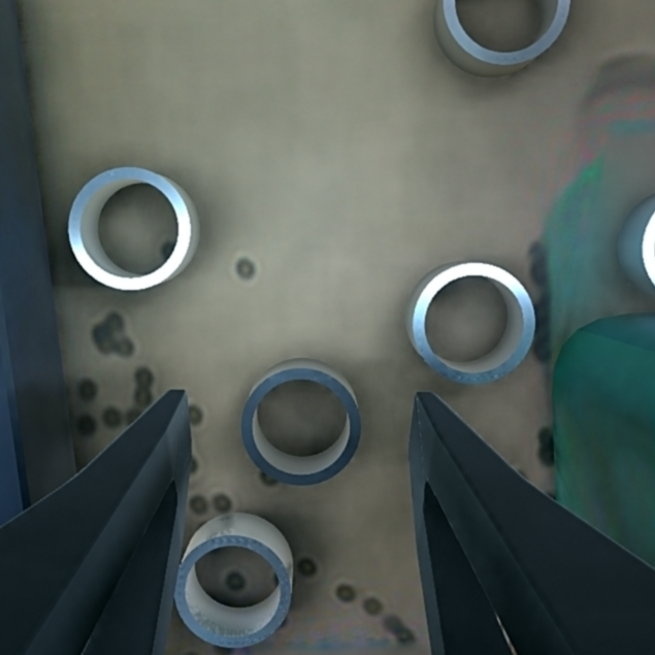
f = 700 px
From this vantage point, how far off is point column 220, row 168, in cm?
14.3 cm.
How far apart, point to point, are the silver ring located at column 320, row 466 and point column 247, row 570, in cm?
3.2 cm.
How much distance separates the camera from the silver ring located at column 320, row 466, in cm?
14.3 cm.
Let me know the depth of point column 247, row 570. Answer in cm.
15.4 cm.
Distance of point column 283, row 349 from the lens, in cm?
14.8 cm.
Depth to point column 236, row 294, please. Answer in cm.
14.6 cm.
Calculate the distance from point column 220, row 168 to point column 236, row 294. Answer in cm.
2.6 cm.
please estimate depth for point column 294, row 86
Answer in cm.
14.1 cm.
